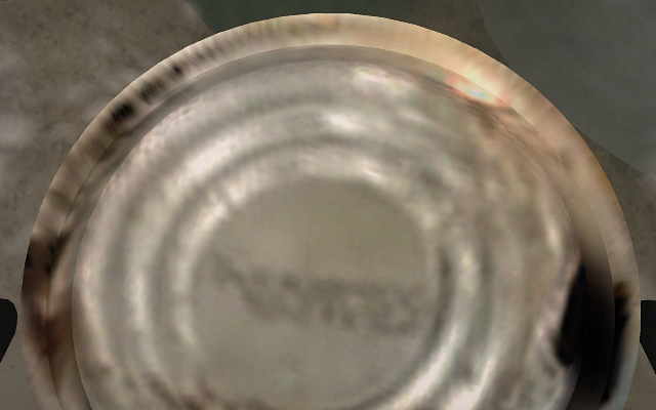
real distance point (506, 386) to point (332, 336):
1 inch.
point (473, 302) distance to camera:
2 inches.
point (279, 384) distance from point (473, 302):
1 inch.
